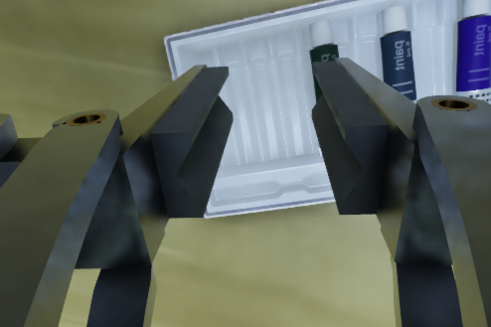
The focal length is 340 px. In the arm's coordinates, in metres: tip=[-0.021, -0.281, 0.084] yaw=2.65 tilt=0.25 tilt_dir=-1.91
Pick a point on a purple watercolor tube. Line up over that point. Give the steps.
Purple watercolor tube: pixel (479, 43)
Where the gripper would land: (277, 90)
Error right in the image: about 0.091 m
Error up in the image: about 0.017 m
Image right, in the arm's axes = (cos(yaw), sin(yaw)) = (cos(2.65), sin(2.65)) = (-0.882, 0.472)
Image up, in the arm's axes = (-sin(yaw), cos(yaw)) = (-0.472, -0.882)
Move = error right * image right + error up * image up = 0.091 * (-0.882, 0.472) + 0.017 * (-0.472, -0.882) = (-0.088, 0.028) m
New position = tip + move = (-0.021, -0.281) + (-0.088, 0.028) = (-0.109, -0.253) m
Length of the move = sqrt((-0.088)^2 + 0.028^2) = 0.092 m
Lined up already (within 0.02 m)? 0.092 >= 0.02, so no
